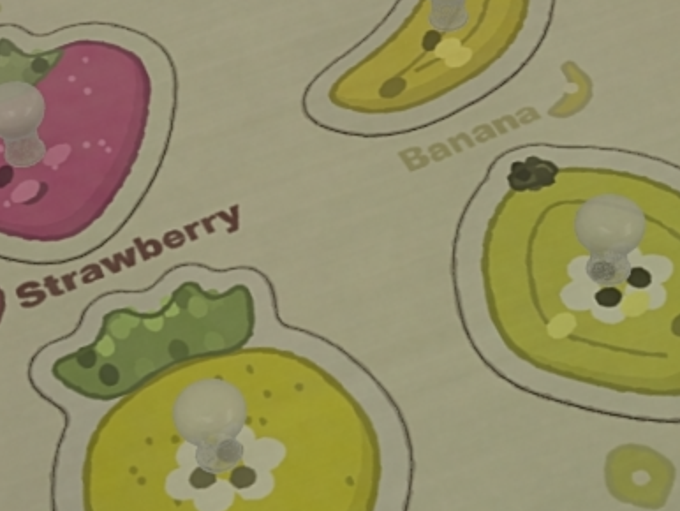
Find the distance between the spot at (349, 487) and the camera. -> About 302 millimetres
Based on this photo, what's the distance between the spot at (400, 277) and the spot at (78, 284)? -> About 53 millimetres
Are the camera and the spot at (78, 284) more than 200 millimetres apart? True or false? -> True
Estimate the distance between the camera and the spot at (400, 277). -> About 327 millimetres
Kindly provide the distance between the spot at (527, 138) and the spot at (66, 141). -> About 80 millimetres
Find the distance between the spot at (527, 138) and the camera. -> About 343 millimetres
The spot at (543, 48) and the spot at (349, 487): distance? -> About 95 millimetres
